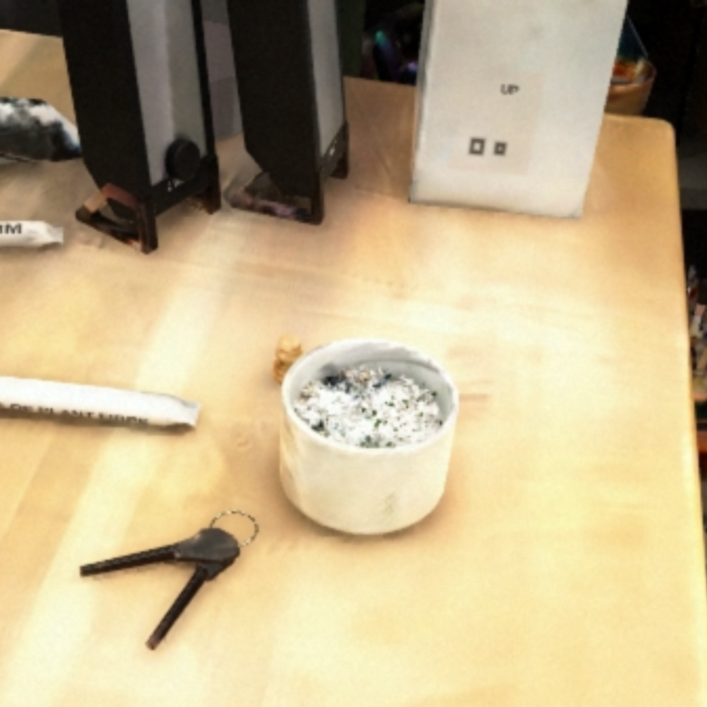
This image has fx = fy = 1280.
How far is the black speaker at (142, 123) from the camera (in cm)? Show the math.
True size ≈ 7.8 cm
Edges: (78, 129), (212, 117)
Apparent size = √((212 − 78)² + (129 − 117)²) = 135 px
Distance from the camera = focal length × true size ÷ apparent size = 1280 × 7.8 ÷ 135 = 74.0 cm
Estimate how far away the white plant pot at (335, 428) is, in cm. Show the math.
True size ≈ 9.4 cm
Edges: (369, 339), (369, 533)
Apparent size = 533 − 339 = 194 px
Distance from the camera = focal length × true size ÷ apparent size = 1280 × 9.4 ÷ 194 = 62.0 cm
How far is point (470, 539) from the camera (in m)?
0.59
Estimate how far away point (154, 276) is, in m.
0.73
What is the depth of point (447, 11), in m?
0.72
